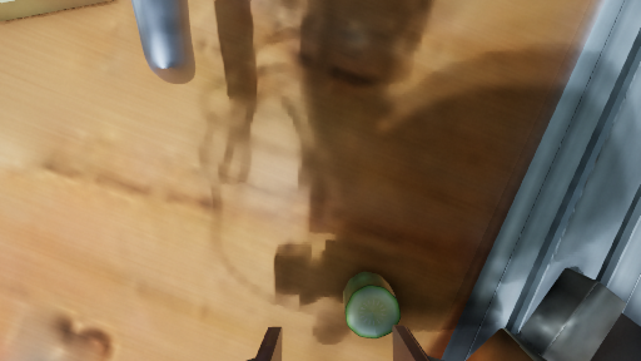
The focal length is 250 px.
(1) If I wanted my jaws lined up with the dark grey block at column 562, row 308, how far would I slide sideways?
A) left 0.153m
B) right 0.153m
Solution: B)
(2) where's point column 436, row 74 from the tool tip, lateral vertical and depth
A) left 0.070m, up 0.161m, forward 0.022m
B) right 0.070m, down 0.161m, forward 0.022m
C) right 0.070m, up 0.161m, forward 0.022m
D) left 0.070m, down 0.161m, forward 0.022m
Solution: C)
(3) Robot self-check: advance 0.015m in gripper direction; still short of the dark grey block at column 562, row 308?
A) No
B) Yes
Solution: B)
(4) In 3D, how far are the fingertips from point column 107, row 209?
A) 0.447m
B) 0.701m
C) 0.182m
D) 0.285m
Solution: C)
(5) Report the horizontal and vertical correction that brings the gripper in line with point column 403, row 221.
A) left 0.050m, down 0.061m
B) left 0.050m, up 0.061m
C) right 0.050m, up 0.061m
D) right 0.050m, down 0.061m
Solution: C)
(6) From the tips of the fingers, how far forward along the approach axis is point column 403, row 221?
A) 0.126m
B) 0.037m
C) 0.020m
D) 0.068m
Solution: B)
